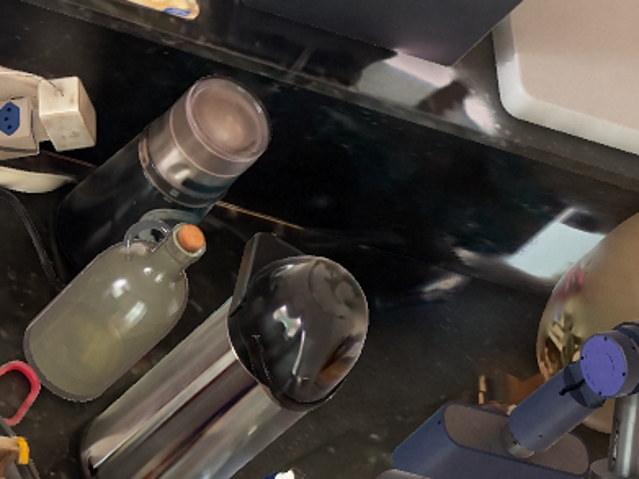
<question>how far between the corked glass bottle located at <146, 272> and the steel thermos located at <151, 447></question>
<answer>Approximately 0.16 meters</answer>
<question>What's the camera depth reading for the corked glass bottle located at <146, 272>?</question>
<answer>Approximately 3.71 meters</answer>
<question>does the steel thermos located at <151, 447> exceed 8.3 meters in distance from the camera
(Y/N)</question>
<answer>N</answer>
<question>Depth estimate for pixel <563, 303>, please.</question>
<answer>Approximately 4.12 meters</answer>
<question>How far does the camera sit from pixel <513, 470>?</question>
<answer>Approximately 3.59 meters</answer>
